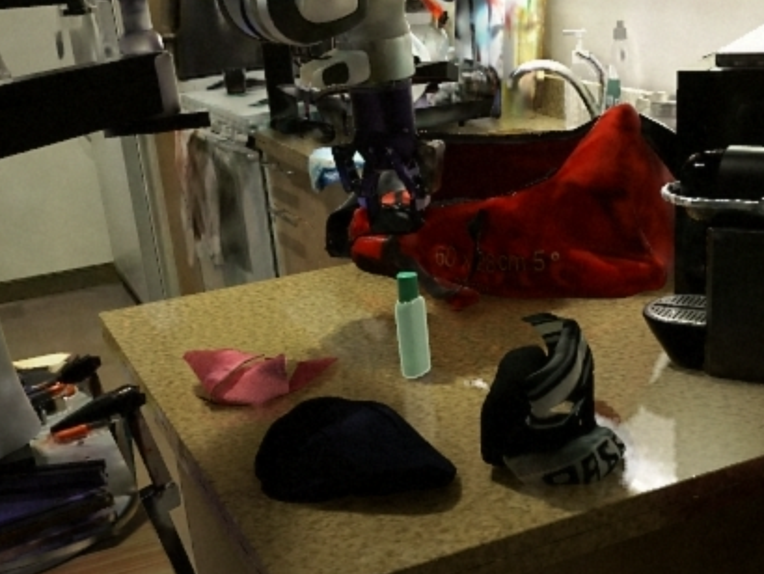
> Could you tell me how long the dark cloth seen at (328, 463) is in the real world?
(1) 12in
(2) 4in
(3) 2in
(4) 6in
4
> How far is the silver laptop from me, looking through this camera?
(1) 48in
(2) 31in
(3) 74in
1
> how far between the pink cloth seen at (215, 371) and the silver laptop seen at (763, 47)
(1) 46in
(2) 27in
2
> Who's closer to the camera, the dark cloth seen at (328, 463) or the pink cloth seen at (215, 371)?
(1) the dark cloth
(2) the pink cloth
1
